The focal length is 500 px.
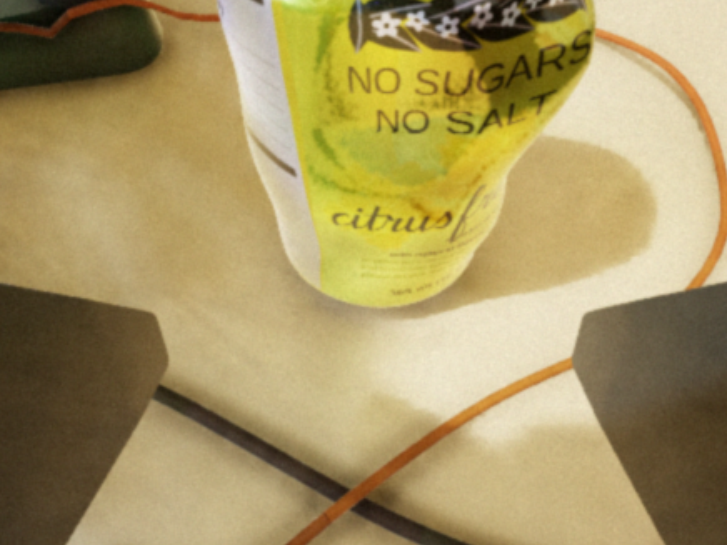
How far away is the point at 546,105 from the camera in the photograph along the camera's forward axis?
0.10 meters

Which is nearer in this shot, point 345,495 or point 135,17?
point 345,495

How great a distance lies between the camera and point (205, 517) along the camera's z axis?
0.441 feet

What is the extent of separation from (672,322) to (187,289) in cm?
14.8

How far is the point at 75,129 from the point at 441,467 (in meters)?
0.20

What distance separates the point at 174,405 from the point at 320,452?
44 millimetres

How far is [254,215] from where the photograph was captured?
0.19 meters

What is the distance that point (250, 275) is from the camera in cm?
17.3

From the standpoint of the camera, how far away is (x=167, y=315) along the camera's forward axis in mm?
166

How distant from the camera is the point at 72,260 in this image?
0.18 meters

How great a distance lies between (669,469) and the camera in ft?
0.20

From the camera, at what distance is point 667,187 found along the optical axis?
0.19 meters

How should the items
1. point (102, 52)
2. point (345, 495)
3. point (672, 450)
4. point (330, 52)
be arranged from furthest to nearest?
1. point (102, 52)
2. point (345, 495)
3. point (330, 52)
4. point (672, 450)

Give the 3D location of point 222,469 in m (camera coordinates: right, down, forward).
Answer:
(-0.039, 0.054, 0.140)

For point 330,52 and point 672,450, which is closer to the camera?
point 672,450

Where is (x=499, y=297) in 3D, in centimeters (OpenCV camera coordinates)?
(4.6, 0.8, 16.5)

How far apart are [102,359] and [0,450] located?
1.9cm

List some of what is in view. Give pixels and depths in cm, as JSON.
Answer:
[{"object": "yellow soda can", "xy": [442, 77], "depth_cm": 8.7}, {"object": "orange cable", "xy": [412, 450], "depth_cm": 13.3}]
